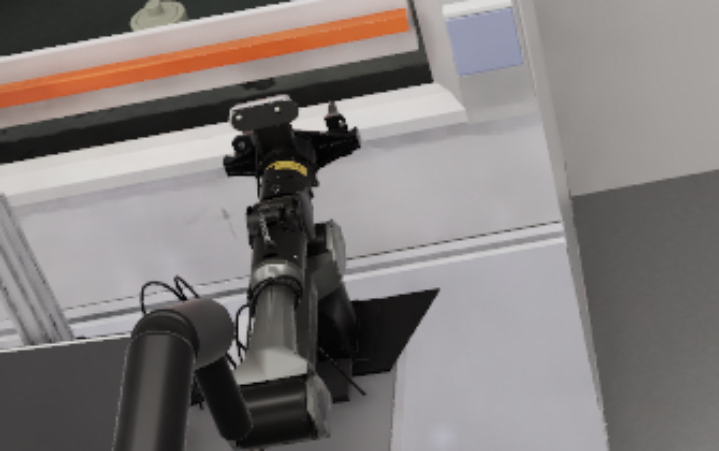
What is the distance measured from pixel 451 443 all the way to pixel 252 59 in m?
0.738

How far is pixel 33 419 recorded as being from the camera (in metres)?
1.648

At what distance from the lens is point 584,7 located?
281.7 centimetres

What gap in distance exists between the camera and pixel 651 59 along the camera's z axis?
9.474 feet

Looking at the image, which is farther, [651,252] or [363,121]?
[651,252]

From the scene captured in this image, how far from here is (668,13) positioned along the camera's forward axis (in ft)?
9.264

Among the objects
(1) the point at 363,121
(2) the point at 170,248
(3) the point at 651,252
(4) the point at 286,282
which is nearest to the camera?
(4) the point at 286,282

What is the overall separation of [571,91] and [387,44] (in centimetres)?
108.7

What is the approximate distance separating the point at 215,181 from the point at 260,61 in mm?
182

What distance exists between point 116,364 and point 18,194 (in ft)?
1.581

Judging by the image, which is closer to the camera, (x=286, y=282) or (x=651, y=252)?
(x=286, y=282)

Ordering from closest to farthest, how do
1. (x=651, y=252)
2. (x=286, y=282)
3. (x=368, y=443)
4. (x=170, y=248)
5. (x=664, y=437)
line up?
(x=286, y=282)
(x=368, y=443)
(x=170, y=248)
(x=664, y=437)
(x=651, y=252)

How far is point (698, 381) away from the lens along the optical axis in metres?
2.614

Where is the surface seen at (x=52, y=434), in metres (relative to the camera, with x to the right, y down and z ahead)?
(-0.330, 0.226, 1.645)

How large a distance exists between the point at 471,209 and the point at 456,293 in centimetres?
14.4

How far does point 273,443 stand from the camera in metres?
1.458

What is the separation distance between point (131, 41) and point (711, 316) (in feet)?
4.273

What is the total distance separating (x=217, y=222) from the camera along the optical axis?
205.9 centimetres

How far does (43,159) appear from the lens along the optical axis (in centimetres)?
204.6

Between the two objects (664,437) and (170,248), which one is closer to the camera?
(170,248)

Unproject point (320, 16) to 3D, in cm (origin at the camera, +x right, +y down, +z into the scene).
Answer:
(-4.9, -26.6, 189.7)

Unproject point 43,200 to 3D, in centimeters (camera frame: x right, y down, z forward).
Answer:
(-42.0, -3.3, 203.2)

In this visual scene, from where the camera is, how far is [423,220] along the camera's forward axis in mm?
2050
